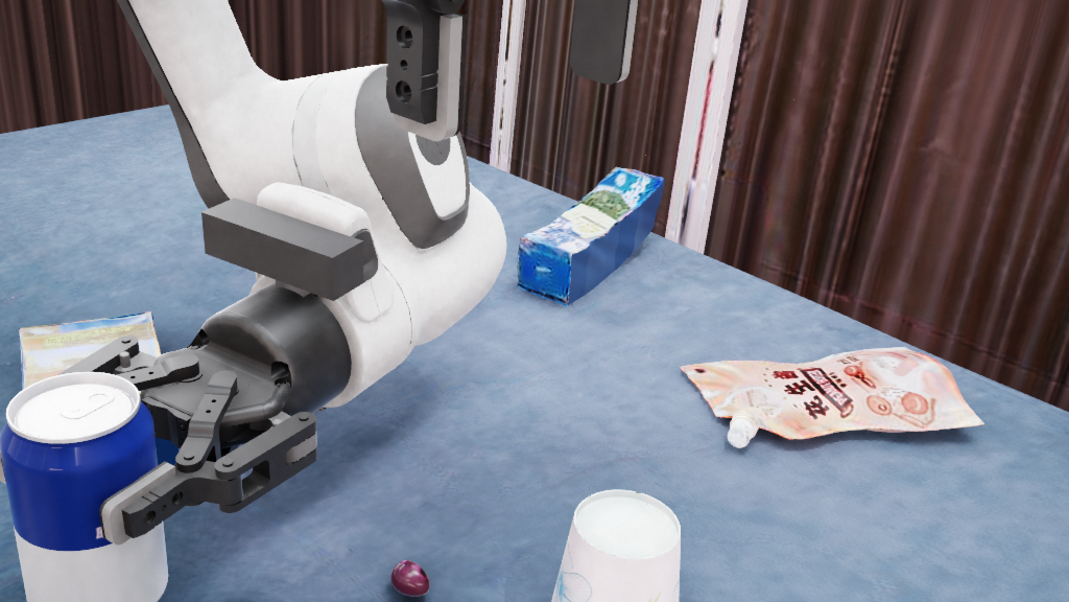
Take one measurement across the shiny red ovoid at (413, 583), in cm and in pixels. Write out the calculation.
Actual size ≈ 2.2 cm
Opposite edges: (395, 565), (424, 594)
Size in the image = sqrt((424 - 395)^2 + (594 - 565)^2) = 41 px
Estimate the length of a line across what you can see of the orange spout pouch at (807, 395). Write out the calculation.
Actual size ≈ 18.1 cm
Opposite edges: (707, 402), (957, 386)
Size in the image = sqrt((957 - 707)^2 + (402 - 386)^2) = 251 px
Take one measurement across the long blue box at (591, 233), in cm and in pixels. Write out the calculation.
Actual size ≈ 7.0 cm
Opposite edges: (572, 206), (616, 268)
Size in the image = sqrt((616 - 572)^2 + (268 - 206)^2) = 76 px
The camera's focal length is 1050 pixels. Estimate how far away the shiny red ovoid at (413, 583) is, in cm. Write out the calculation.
Distance from the camera = focal length * actual size / size in the image = 1050 * 2.2 / 41 = 56.3 cm
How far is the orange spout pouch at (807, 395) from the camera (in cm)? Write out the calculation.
Distance from the camera = focal length * actual size / size in the image = 1050 * 18.1 / 251 = 75.7 cm
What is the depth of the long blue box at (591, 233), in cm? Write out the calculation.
Distance from the camera = focal length * actual size / size in the image = 1050 * 7.0 / 76 = 96.7 cm
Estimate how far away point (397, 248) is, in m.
0.625
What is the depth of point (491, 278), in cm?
70.0
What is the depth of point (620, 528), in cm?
51.1
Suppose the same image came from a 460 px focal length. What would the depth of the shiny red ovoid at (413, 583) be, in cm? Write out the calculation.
Distance from the camera = focal length * actual size / size in the image = 460 * 2.2 / 41 = 24.7 cm
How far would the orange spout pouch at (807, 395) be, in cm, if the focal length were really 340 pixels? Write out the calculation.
Distance from the camera = focal length * actual size / size in the image = 340 * 18.1 / 251 = 24.5 cm
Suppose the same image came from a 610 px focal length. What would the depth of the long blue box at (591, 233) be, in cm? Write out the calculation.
Distance from the camera = focal length * actual size / size in the image = 610 * 7.0 / 76 = 56.2 cm
